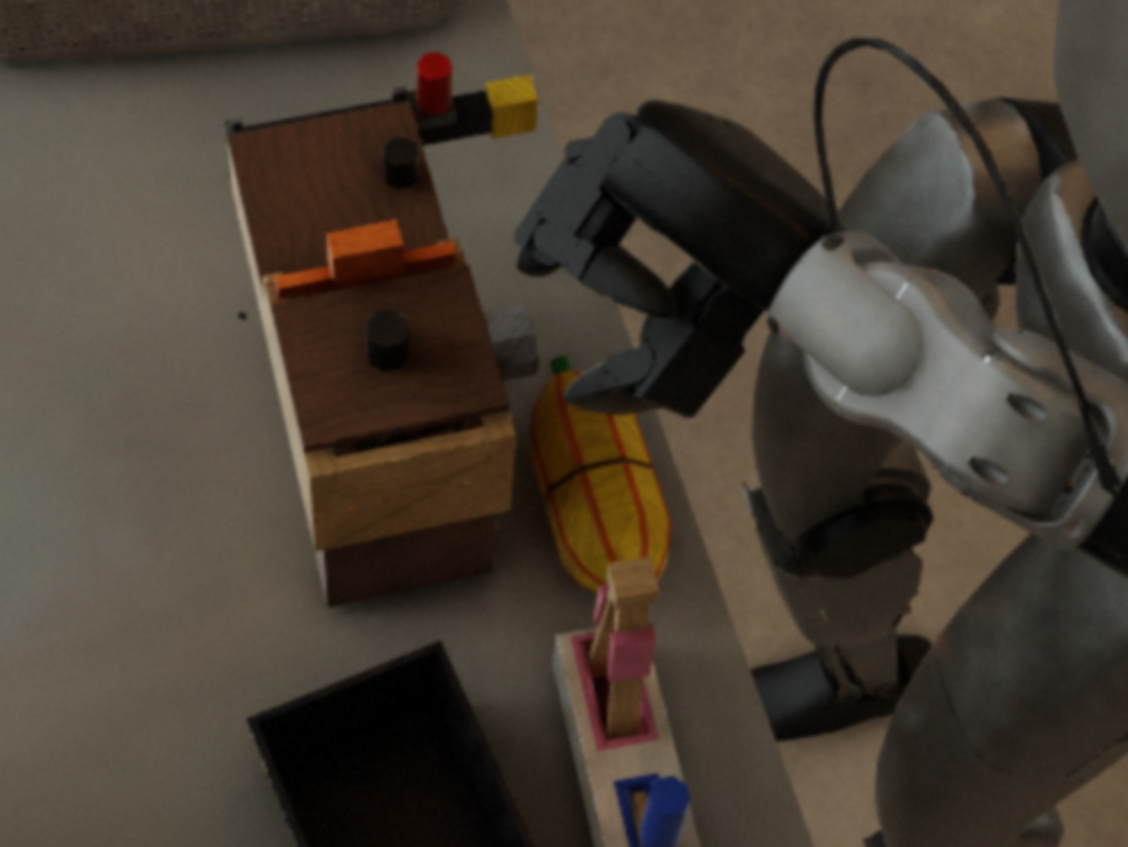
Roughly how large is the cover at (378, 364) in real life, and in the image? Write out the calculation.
Real size ≈ 8.0 cm
Opposite edges: (288, 383), (490, 341)
Apparent size = √((490 − 288)² + (383 − 341)²) = 206 px
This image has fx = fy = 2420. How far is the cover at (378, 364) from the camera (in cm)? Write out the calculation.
Depth = focal length × real size ÷ apparent size = 2420 × 8.0 ÷ 206 = 94.0 cm
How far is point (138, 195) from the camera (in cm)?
113.4
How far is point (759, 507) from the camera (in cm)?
158.7
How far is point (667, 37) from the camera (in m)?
2.133
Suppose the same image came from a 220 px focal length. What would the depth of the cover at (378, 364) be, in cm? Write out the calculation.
Depth = focal length × real size ÷ apparent size = 220 × 8.0 ÷ 206 = 8.5 cm
